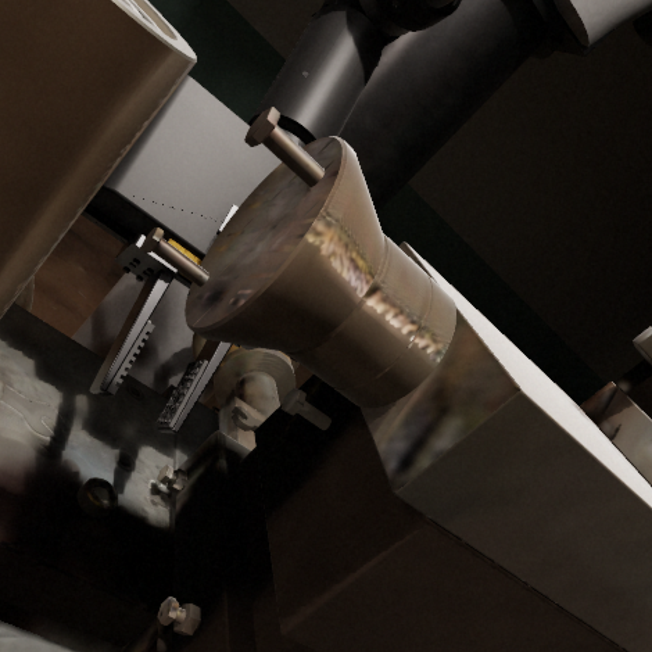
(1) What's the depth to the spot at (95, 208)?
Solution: About 305mm from the camera.
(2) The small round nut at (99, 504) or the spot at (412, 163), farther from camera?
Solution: The more distant is the spot at (412, 163).
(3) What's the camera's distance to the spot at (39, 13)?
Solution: 172mm, roughly.
